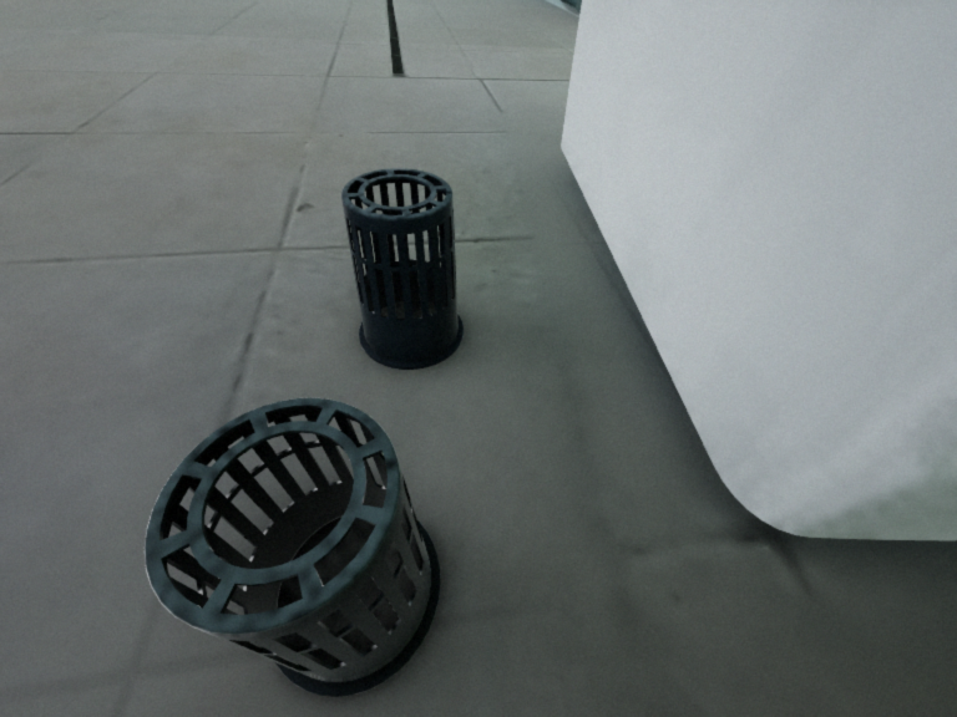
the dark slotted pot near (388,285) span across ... 0.064 m.
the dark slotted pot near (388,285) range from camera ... 0.229 m.
